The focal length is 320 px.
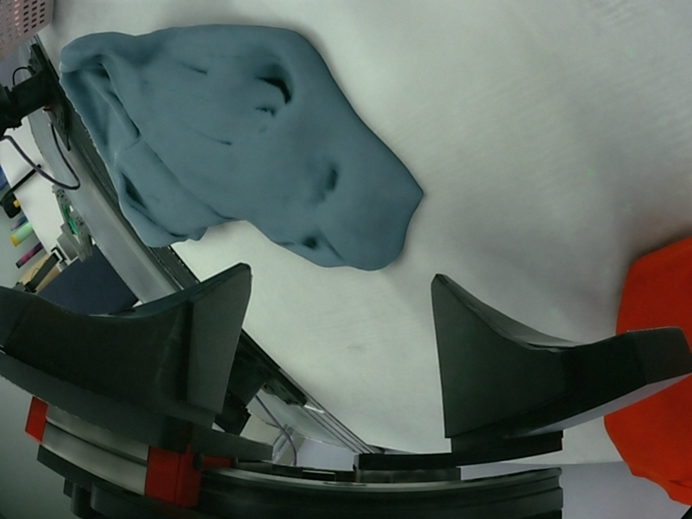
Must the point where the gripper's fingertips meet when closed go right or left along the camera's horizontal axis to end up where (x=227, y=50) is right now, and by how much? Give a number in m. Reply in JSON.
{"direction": "left", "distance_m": 0.059}

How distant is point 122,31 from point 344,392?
473mm

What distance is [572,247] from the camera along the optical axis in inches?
5.43

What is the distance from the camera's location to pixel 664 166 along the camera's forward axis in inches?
3.48

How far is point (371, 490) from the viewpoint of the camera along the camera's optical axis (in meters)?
0.032

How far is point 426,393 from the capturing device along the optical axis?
11.61 inches

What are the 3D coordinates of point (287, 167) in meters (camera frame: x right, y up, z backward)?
(-0.031, 0.050, -0.169)

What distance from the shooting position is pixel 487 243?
0.165 meters

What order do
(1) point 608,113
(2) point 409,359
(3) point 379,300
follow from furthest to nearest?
(2) point 409,359, (3) point 379,300, (1) point 608,113

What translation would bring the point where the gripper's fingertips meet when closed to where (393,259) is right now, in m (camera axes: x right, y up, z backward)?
(0.032, 0.003, -0.054)

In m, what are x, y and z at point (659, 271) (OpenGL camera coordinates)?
(0.132, -0.005, -0.091)

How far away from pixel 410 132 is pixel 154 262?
0.474 m

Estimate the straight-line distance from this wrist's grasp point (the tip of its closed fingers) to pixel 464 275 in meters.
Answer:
0.085

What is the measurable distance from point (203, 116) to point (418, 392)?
11.79 inches

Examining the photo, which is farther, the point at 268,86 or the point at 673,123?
the point at 268,86

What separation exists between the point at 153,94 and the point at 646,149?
25.8 cm

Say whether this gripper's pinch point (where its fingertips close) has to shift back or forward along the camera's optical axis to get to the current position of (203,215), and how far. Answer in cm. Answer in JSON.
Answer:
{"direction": "forward", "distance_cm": 8.2}

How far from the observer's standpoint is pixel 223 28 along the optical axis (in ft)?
0.432

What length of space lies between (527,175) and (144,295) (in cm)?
85.9

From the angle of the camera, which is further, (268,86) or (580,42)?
(268,86)

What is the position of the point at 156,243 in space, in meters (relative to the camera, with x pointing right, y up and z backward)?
(-0.183, 0.015, -0.277)

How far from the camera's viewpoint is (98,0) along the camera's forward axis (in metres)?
0.181

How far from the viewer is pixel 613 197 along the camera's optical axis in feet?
0.366

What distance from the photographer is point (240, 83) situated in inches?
5.97

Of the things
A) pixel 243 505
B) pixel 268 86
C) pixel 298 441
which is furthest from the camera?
pixel 298 441

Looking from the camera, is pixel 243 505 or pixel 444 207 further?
pixel 444 207

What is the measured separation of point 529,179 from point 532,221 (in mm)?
23
